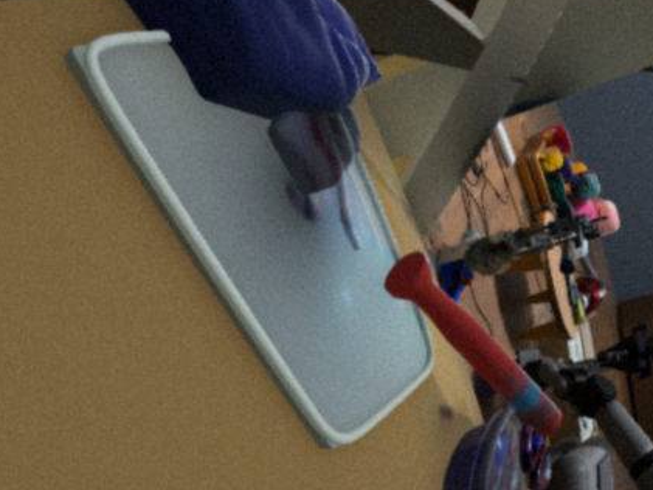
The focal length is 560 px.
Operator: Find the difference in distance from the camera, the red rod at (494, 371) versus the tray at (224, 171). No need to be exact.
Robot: 5 inches
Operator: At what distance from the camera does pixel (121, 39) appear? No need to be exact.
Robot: 8 inches
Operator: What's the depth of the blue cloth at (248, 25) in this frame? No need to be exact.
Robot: 9 inches
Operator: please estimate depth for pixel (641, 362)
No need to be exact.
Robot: 37 inches
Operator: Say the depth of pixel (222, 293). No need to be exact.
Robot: 9 inches
